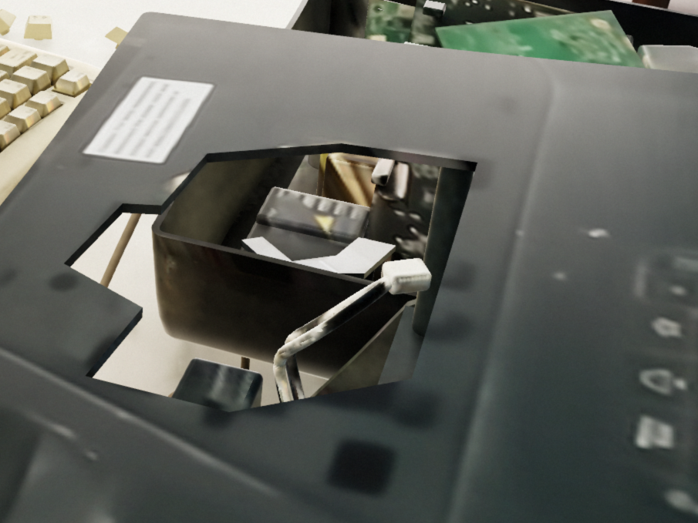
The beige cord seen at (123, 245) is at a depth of four hundred fifty-eight millimetres.
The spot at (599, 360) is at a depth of two hundred sixty millimetres.
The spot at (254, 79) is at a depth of three hundred fifty-nine millimetres.
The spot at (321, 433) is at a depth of two hundred forty-two millimetres.
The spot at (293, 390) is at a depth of three hundred thirty-three millimetres.
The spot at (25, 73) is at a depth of six hundred forty-four millimetres.
